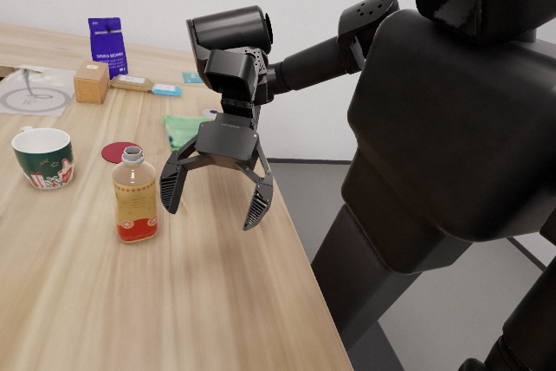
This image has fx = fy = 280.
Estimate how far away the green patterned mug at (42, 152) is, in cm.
56.9
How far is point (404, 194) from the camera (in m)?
0.432
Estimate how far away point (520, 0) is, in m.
0.263
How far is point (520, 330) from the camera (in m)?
0.322
